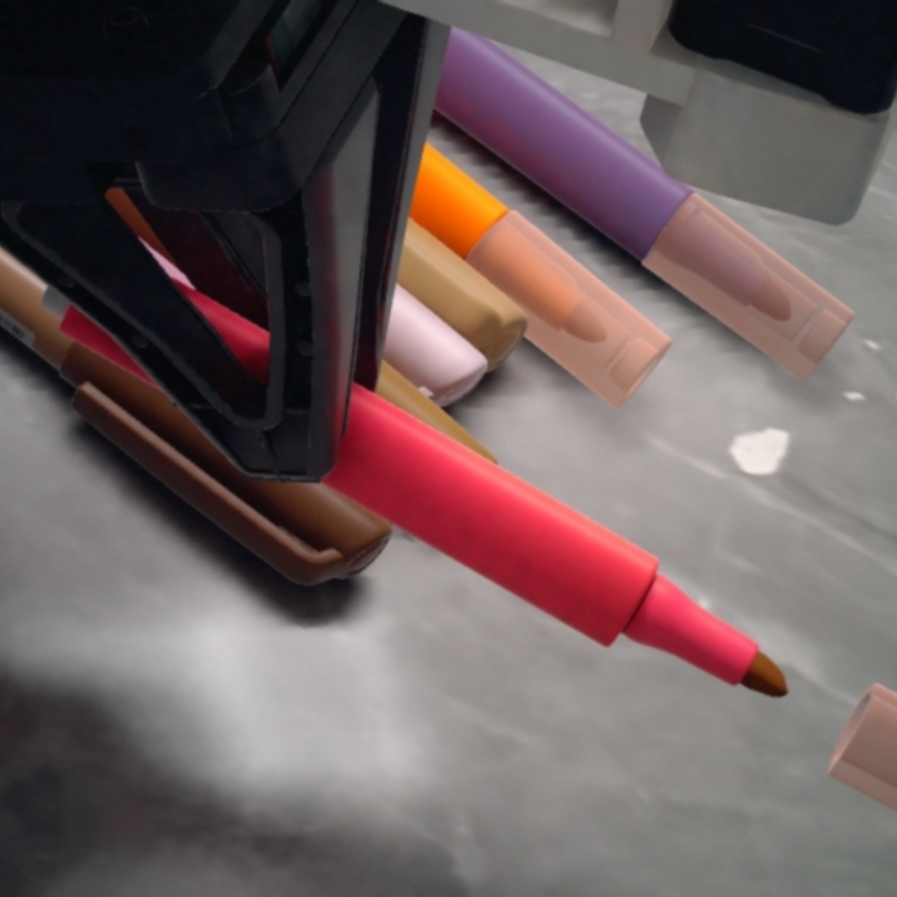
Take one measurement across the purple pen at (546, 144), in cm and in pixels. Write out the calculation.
Actual span ~ 1.5 cm
Opposite edges: (524, 174), (577, 104)
Span in the image = sqrt((577 - 524)**2 + (174 - 104)**2) = 88 px
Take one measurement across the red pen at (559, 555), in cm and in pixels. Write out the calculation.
Actual span ~ 1.5 cm
Opposite edges: (532, 604), (583, 515)
Span in the image = sqrt((583 - 532)**2 + (604 - 515)**2) = 103 px
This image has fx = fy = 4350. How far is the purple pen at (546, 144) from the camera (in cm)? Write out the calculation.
Distance = focal length * actual span / span in the image = 4350 * 1.5 / 88 = 74.1 cm
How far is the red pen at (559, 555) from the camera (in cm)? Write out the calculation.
Distance = focal length * actual span / span in the image = 4350 * 1.5 / 103 = 63.3 cm
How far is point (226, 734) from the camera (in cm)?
66.6
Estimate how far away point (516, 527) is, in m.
0.635
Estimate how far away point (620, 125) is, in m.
0.780
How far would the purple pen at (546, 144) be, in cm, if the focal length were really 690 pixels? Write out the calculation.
Distance = focal length * actual span / span in the image = 690 * 1.5 / 88 = 11.8 cm
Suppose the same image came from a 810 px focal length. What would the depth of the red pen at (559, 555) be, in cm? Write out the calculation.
Distance = focal length * actual span / span in the image = 810 * 1.5 / 103 = 11.8 cm
